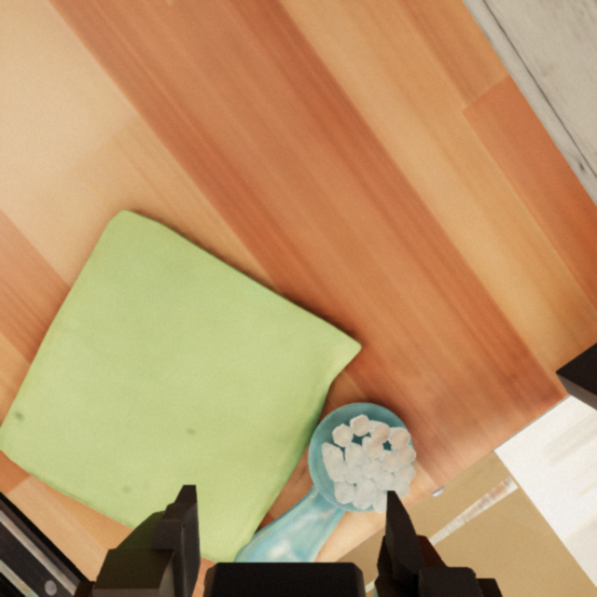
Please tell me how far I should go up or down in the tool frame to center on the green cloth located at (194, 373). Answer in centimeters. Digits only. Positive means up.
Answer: 2.2
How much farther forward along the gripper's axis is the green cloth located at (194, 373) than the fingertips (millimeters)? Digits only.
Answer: 54
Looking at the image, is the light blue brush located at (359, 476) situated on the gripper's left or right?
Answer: right
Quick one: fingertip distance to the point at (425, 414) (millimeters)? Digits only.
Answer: 79
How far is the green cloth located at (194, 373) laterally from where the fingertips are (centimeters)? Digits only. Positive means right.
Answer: -3.5
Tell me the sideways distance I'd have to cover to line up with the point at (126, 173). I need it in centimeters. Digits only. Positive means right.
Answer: -5.6
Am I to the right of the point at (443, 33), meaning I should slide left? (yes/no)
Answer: no
